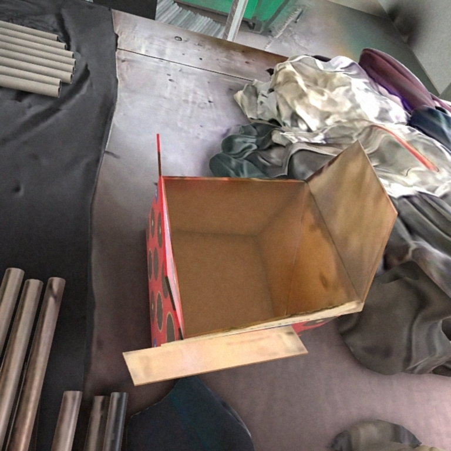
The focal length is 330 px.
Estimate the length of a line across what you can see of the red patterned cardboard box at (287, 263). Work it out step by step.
Actual span ≈ 18.6 cm
Edges: (147, 259), (377, 266)
Apparent span = √((377 − 147)² + (266 − 259)²) = 230 px
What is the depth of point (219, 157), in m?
0.399
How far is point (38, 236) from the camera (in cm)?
31.2
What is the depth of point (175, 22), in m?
1.369
